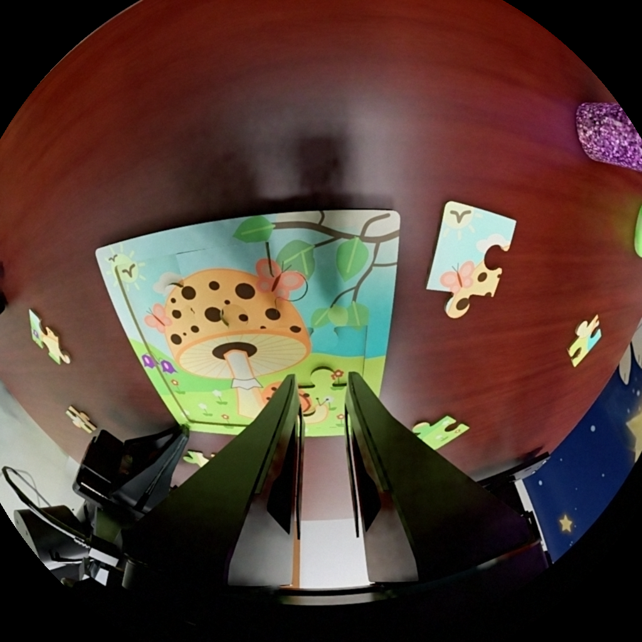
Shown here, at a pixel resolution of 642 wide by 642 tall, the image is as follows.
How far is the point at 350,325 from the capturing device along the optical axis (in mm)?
115

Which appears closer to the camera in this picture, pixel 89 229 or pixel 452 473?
pixel 452 473

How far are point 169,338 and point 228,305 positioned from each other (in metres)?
0.045

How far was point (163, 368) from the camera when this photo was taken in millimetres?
134

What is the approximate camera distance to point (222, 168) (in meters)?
0.081

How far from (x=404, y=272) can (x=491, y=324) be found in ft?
0.222

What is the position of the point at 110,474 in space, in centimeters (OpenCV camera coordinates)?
(-16.9, 12.3, 12.7)

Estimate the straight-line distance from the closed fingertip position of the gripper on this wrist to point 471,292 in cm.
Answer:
8.5

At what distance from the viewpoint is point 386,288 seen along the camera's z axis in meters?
0.105

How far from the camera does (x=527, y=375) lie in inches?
5.95

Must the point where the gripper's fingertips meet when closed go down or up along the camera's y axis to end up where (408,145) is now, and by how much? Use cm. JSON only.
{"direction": "up", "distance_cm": 9.4}

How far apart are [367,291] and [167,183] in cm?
9.8

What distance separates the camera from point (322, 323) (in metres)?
0.114

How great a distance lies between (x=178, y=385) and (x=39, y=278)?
137 mm

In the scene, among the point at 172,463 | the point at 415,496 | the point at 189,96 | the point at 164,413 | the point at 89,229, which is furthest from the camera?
the point at 164,413

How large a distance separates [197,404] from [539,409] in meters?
0.314

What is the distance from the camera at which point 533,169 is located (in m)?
0.075

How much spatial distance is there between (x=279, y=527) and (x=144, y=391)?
0.156 m

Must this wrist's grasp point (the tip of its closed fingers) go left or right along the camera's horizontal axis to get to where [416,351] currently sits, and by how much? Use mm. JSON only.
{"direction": "right", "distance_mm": 52}

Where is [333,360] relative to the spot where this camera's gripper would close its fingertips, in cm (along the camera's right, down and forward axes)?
(0.6, -0.6, 3.1)

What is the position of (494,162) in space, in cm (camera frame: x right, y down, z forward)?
(7.5, -6.9, 7.7)

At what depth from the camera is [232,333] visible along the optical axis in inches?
4.72

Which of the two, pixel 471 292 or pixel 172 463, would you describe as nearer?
pixel 471 292

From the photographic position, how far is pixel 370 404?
0.235ft

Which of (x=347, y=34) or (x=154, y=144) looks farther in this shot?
(x=154, y=144)

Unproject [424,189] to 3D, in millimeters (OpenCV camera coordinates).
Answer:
(42, -53, 87)

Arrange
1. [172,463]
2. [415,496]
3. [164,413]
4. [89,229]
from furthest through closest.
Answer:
[164,413]
[172,463]
[89,229]
[415,496]
